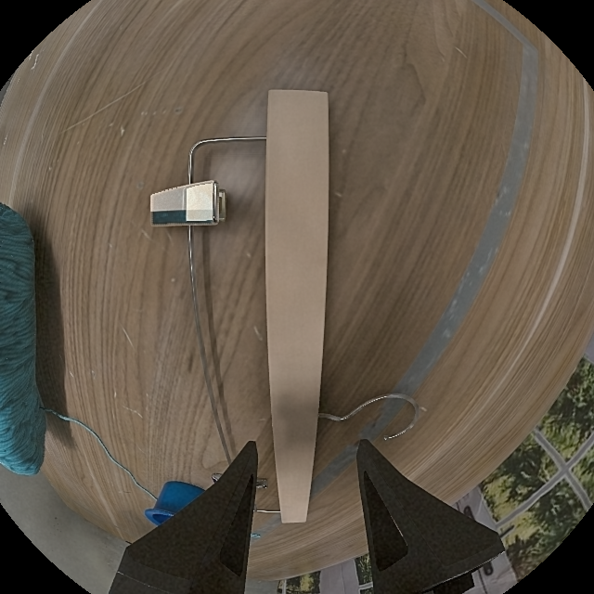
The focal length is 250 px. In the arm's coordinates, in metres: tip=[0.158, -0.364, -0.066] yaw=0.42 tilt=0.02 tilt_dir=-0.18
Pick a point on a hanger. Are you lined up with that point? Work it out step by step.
Hanger: pixel (296, 412)
Spot straight below the gripper: (305, 403)
Gap right in the picture ≈ -0.005 m
Gap up in the picture ≈ -0.006 m
Picture right, in the arm's axes = (cos(yaw), sin(yaw)) = (cos(0.42), sin(0.42)) = (0.913, 0.408)
Picture up, in the arm's axes = (-sin(yaw), cos(yaw)) = (-0.408, 0.913)
Move = gap right × picture right + gap up × picture up = -0.005 × (0.913, 0.408) + (-0.006) × (-0.408, 0.913) = (-0.002, -0.008) m
Goal = tip + move = (0.158, -0.364) + (-0.002, -0.008) = (0.156, -0.372) m
Distance to move = √((-0.002)² + (-0.008)²) = 0.008 m
Lined up (within 0.02 m)? 0.008 < 0.02, so yes
